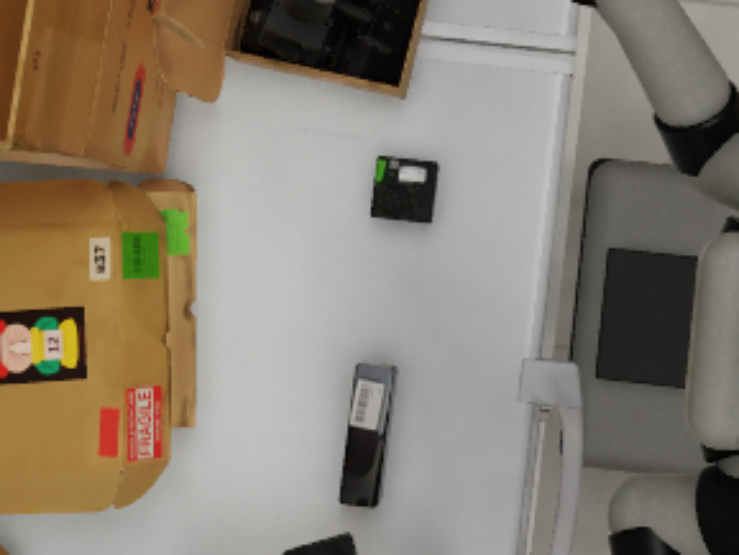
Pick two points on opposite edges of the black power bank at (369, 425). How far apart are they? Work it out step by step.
Actual size ≈ 15.6 cm
Edges: (359, 505), (377, 363)
Apparent size = √((377 − 359)² + (505 − 363)²) = 143 px
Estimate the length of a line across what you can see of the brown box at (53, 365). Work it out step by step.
Actual size ≈ 35.8 cm
Edges: (53, 179), (53, 514)
Apparent size = 514 − 179 = 335 px
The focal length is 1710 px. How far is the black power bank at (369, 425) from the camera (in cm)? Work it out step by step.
Depth = focal length × actual size / apparent size = 1710 × 15.6 / 143 = 186.5 cm
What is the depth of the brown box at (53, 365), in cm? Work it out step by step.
Depth = focal length × actual size / apparent size = 1710 × 35.8 / 335 = 182.7 cm
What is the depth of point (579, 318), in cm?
264.1
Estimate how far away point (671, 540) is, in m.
1.597
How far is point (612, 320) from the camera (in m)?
2.609
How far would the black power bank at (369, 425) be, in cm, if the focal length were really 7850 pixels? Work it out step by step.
Depth = focal length × actual size / apparent size = 7850 × 15.6 / 143 = 856.4 cm
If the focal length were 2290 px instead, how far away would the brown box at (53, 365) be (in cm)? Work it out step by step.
Depth = focal length × actual size / apparent size = 2290 × 35.8 / 335 = 244.7 cm
